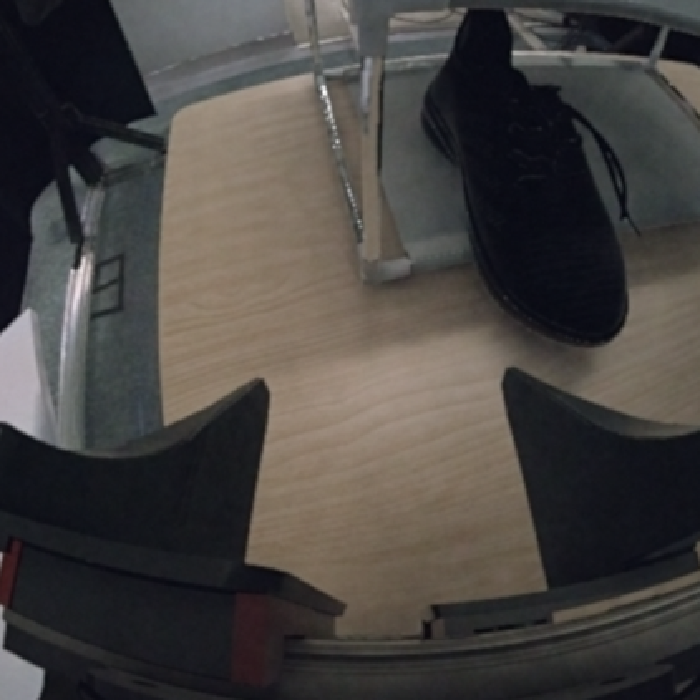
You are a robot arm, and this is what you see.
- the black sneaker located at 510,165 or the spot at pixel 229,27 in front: The black sneaker located at 510,165
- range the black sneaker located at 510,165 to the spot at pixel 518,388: 0.157 meters
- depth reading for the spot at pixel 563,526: 0.096 meters
